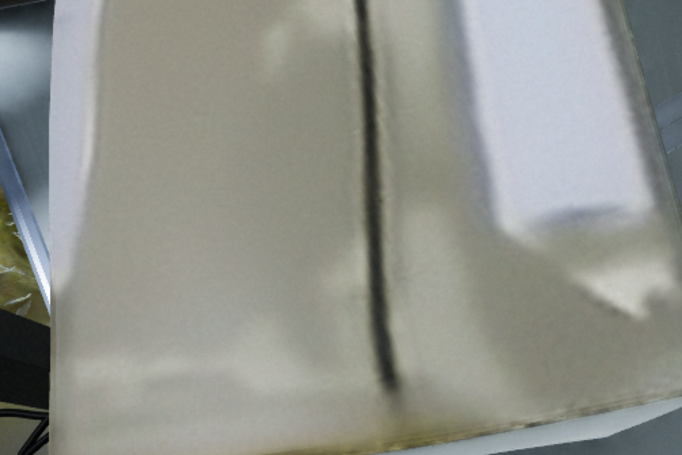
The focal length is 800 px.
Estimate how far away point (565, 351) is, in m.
0.146
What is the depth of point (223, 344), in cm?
15.5
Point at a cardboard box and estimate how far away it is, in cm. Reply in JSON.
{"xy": [379, 249], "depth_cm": 15.7}
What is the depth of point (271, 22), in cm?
18.5
